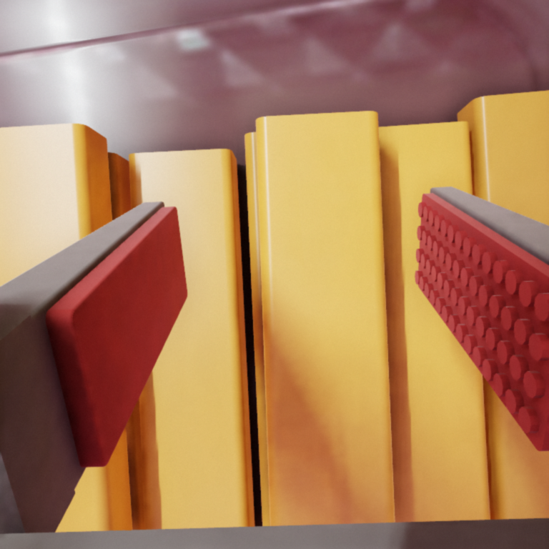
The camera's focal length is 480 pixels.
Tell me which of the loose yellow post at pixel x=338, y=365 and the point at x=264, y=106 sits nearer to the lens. The loose yellow post at pixel x=338, y=365.
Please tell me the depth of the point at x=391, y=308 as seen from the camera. 5.6 in.
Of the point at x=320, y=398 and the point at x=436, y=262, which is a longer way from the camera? The point at x=320, y=398.
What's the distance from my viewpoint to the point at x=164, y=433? 5.7 in.
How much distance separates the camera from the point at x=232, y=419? 5.7 in.
